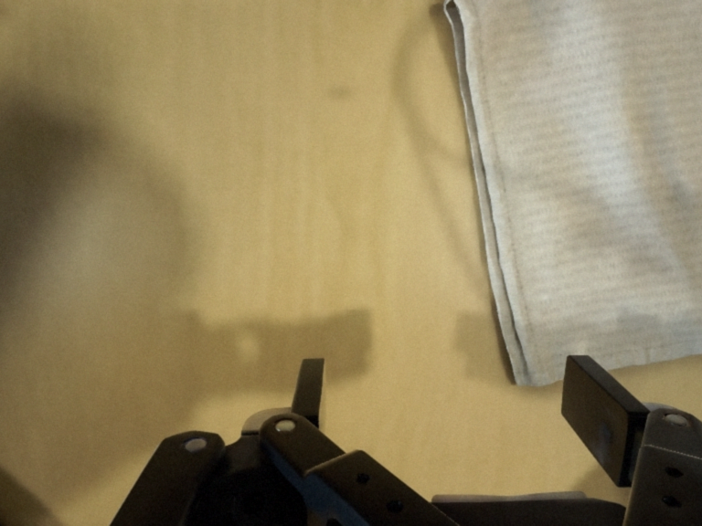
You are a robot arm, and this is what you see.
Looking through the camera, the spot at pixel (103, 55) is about 259 mm away.
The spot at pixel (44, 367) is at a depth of 268 mm.
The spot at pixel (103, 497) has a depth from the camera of 272 mm.
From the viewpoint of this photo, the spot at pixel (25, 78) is 259 mm away.
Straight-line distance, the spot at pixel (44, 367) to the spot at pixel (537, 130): 284 mm.
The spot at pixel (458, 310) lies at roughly 270 mm from the camera.
